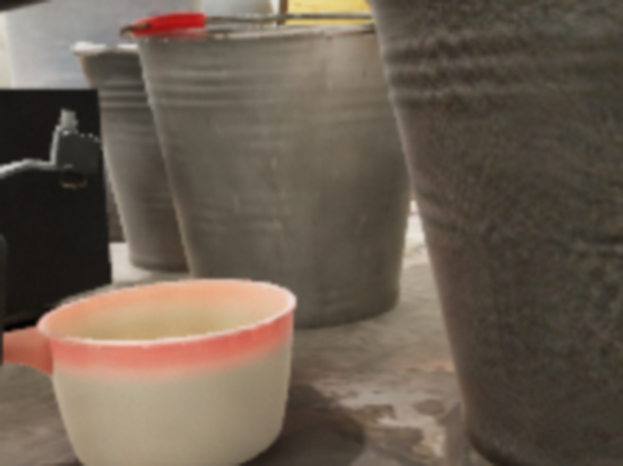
Of the spot at [462, 361] and the grey metal bucket @ [557, 221], the one in front from the camera's view is the grey metal bucket @ [557, 221].
In camera coordinates, the spot at [593, 419] has a depth of 0.433m.
Looking at the spot at [571, 436] and the spot at [65, 179], the one further back is the spot at [65, 179].
As for the plastic scoop @ [163, 366] and the spot at [51, 249], the farther away is the spot at [51, 249].
The estimated depth of the spot at [96, 336] from the camera is 0.604m.
The distance from the plastic scoop @ [163, 366] to the spot at [51, 249] is 0.376m.
